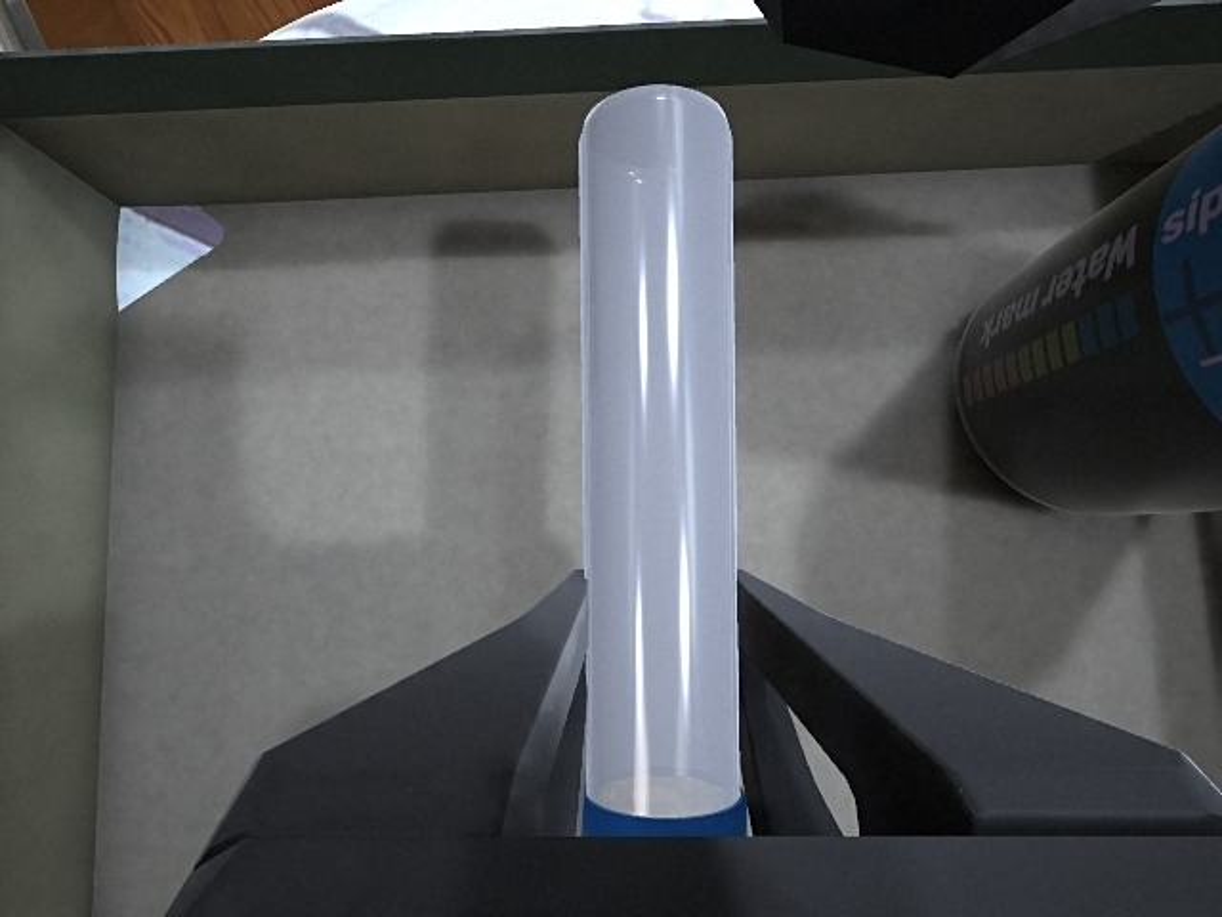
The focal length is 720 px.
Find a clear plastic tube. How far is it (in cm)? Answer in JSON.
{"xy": [659, 684], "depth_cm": 10.3}
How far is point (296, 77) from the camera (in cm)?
14.1
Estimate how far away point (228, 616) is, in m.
0.176
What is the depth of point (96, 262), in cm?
17.8
